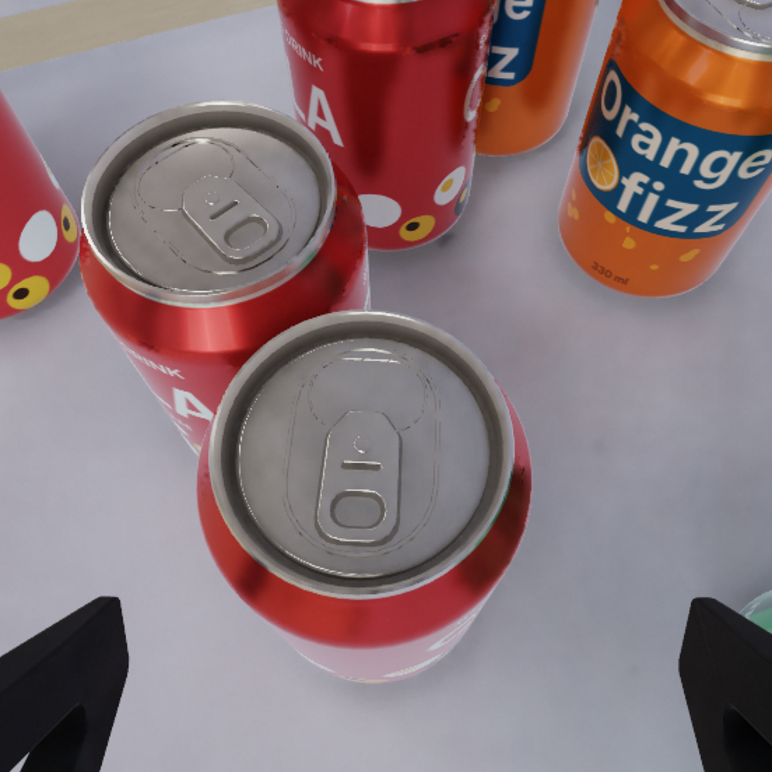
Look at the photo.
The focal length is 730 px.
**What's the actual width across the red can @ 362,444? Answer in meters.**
Something like 0.060m.

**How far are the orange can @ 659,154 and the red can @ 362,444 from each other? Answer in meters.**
Best guess: 0.137m.

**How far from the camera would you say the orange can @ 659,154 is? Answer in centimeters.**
Roughly 21.3cm.

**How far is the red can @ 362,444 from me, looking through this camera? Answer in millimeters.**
Roughly 131mm from the viewpoint.

